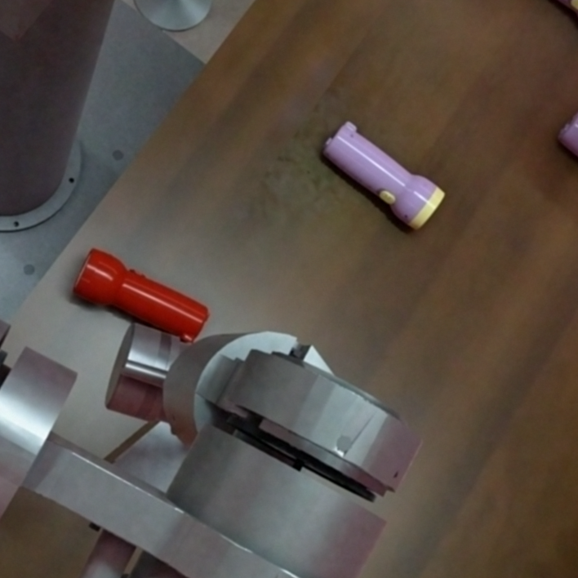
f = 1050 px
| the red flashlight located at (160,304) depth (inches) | 36.2 |
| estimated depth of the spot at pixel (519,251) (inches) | 42.5 |
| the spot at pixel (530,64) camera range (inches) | 44.5 |
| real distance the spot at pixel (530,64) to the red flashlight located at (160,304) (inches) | 19.1 |
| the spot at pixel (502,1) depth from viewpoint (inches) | 44.7 |
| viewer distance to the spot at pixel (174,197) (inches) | 38.7 |
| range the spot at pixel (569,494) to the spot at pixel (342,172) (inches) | 15.1 |
